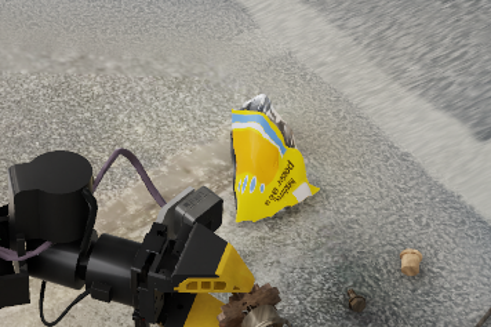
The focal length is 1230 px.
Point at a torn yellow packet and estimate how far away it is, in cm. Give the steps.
Location: (280, 173)
Endpoints: (232, 109), (281, 212)
Span in pixels = √((281 - 232)² + (212 - 109)²) = 114 px
True span ≈ 13.2 cm
Depth = focal length · true span / span in pixels = 1230 · 13.2 / 114 = 142.4 cm
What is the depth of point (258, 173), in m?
1.418
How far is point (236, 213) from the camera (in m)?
1.443
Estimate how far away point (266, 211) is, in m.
1.433
